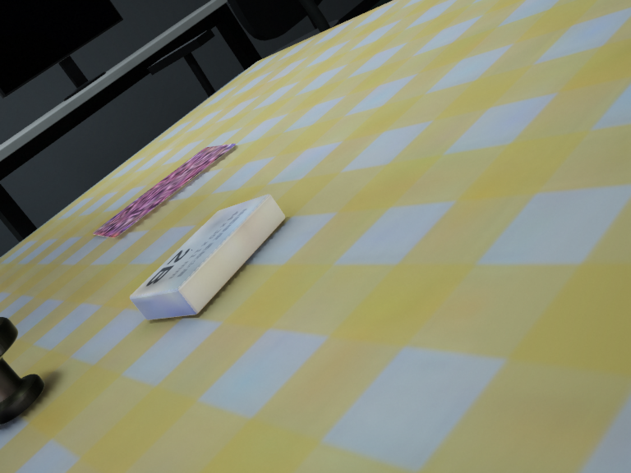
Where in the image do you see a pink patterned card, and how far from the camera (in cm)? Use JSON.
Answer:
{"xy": [138, 213], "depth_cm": 43.5}

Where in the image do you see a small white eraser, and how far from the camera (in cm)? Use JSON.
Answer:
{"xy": [247, 219], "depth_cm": 26.7}

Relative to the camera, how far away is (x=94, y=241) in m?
0.449

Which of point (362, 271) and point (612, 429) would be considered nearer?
point (612, 429)

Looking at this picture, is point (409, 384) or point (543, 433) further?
point (409, 384)

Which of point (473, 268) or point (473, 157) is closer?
point (473, 268)

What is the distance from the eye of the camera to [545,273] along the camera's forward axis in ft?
0.509

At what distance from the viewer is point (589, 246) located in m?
0.154

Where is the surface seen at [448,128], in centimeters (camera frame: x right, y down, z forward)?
(4.5, -3.6, 26.3)

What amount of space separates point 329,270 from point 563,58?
110 millimetres

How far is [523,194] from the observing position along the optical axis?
0.622 ft

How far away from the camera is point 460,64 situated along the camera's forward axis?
1.055 ft

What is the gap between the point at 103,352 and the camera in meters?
0.271

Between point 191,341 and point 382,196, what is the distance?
7.3 centimetres

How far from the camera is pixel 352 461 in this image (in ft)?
0.458

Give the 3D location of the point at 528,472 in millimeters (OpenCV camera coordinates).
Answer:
(31, 34, 113)

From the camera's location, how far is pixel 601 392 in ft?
0.389

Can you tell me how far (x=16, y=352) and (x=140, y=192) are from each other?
0.179 m
